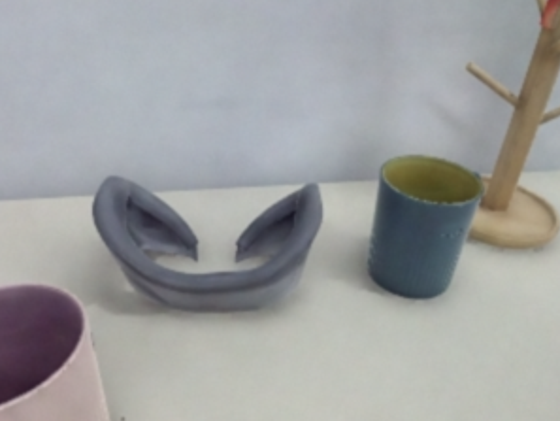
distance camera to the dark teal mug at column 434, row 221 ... 353 millimetres
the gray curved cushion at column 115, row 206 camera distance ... 355 millimetres
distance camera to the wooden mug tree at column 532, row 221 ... 492 millimetres
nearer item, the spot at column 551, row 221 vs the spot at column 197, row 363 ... the spot at column 197, row 363
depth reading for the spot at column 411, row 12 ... 466 millimetres
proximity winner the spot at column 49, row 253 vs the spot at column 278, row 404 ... the spot at column 278, row 404
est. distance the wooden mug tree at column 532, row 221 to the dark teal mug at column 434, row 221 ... 202 millimetres
